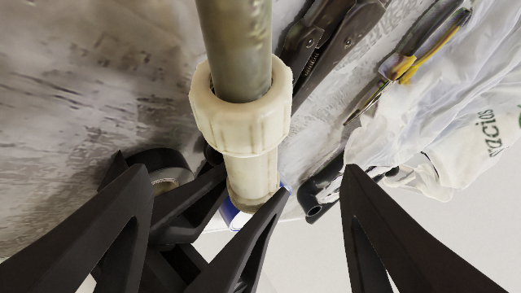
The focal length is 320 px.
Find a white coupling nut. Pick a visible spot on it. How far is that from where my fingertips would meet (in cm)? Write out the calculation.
Where the fingertips would meet: pixel (246, 177), depth ≈ 9.8 cm
White coupling nut: pixel (228, 124), depth ≈ 10.8 cm
Forward = object depth − fingertip depth = 10.8 − 9.8 = 1.0 cm
Right of the fingertips ≈ -0.6 cm
Down from the fingertips ≈ -1.7 cm
Distance = √(forward² + right² + down²) = √(1.0² + (-0.6)² + (-1.7)²) = 2.1 cm
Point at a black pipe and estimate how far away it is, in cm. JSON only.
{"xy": [312, 188], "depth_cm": 44.9}
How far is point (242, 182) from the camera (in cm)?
15.8
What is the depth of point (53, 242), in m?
0.06
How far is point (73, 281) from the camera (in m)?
0.06
